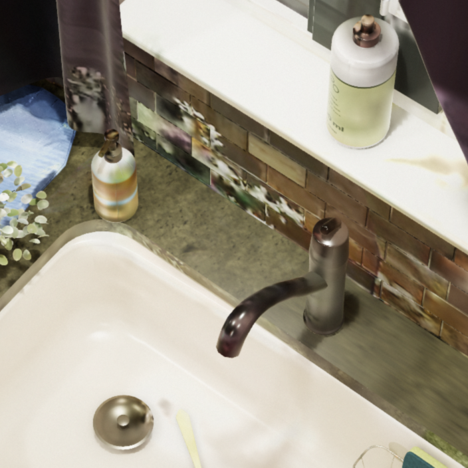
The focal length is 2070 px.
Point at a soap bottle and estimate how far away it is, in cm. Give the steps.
Location: (351, 116)
Edge pixels: (329, 78), (394, 84)
Apparent span = sqrt((394 - 329)^2 + (84 - 78)^2) = 65 px
Physical span ≈ 8.1 cm
Distance from the camera = focal length * physical span / apparent span = 2070 * 8.1 / 65 = 258.0 cm
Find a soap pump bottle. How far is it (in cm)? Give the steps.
Location: (119, 187)
Edge pixels: (93, 187), (136, 183)
Apparent span = sqrt((136 - 93)^2 + (187 - 183)^2) = 43 px
Physical span ≈ 6.1 cm
Distance from the camera = focal length * physical span / apparent span = 2070 * 6.1 / 43 = 293.7 cm
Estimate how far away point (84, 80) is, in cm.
287.7
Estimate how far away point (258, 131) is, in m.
2.770
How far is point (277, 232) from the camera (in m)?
2.923
